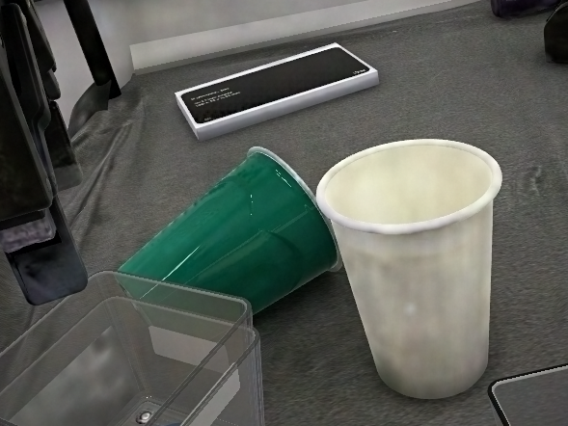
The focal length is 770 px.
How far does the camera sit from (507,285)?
1.543 feet

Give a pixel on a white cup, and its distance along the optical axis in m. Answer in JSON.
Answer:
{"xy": [412, 218], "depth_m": 0.427}

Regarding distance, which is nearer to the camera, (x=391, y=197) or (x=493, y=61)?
(x=391, y=197)

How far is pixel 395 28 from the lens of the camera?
0.932 metres

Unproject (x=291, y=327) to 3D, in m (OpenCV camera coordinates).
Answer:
(0.005, 0.070, 0.475)

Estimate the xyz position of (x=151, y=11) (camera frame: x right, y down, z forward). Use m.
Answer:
(-0.167, -0.255, 0.965)

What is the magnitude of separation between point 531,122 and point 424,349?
0.332m

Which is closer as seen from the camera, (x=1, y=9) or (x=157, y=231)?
(x=1, y=9)

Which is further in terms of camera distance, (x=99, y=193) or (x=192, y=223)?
(x=99, y=193)

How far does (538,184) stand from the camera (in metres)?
0.567

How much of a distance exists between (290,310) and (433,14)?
0.577 metres

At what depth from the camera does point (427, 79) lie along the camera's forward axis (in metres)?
0.785

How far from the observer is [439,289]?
363 millimetres

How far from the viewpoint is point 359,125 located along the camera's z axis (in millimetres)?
715

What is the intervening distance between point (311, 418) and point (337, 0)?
0.672 meters

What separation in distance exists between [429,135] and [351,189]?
280 mm

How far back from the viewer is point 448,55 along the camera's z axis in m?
0.823

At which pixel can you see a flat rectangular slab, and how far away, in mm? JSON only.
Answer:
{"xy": [244, 89], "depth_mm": 813}

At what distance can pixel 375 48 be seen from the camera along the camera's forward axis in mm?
887
